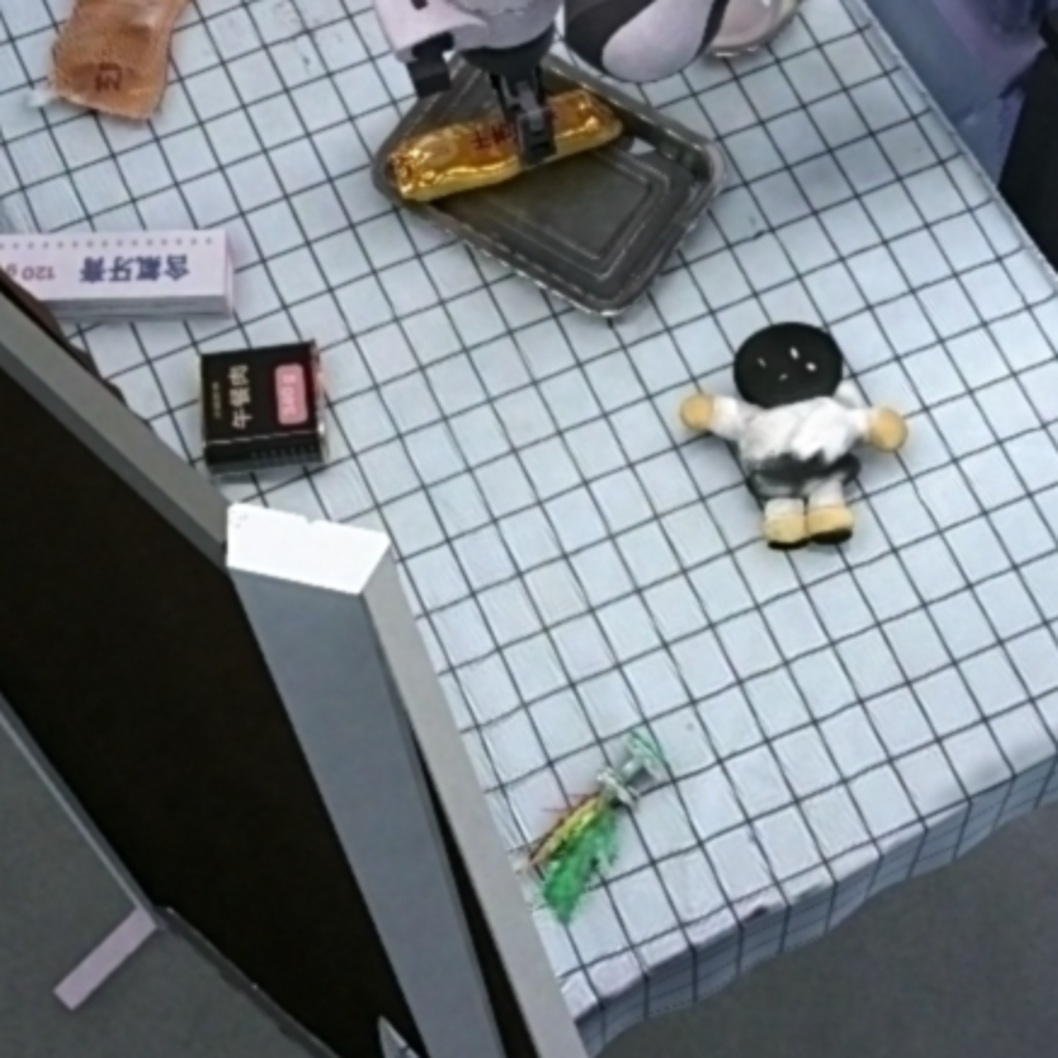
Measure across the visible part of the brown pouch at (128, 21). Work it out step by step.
True span: about 8.7 cm
Opposite edges: (74, 4), (171, 35)
Apparent span = sqrt((171 - 74)^2 + (35 - 4)^2) = 102 px
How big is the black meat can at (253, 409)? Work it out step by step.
True span: about 8.9 cm
Opposite edges: (201, 415), (324, 402)
Apparent span = sqrt((324 - 201)^2 + (415 - 402)^2) = 124 px
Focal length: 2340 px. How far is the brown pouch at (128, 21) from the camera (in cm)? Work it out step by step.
Depth = focal length * true span / apparent span = 2340 * 8.7 / 102 = 199.6 cm
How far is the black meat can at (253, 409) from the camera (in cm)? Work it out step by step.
Depth = focal length * true span / apparent span = 2340 * 8.9 / 124 = 168.0 cm
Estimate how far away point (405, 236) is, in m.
1.821
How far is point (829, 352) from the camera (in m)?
1.711
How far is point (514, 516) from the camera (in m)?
1.720
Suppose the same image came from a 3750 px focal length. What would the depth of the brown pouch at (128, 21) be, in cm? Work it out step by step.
Depth = focal length * true span / apparent span = 3750 * 8.7 / 102 = 319.9 cm
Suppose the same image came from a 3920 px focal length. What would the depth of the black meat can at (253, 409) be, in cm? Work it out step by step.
Depth = focal length * true span / apparent span = 3920 * 8.9 / 124 = 281.4 cm
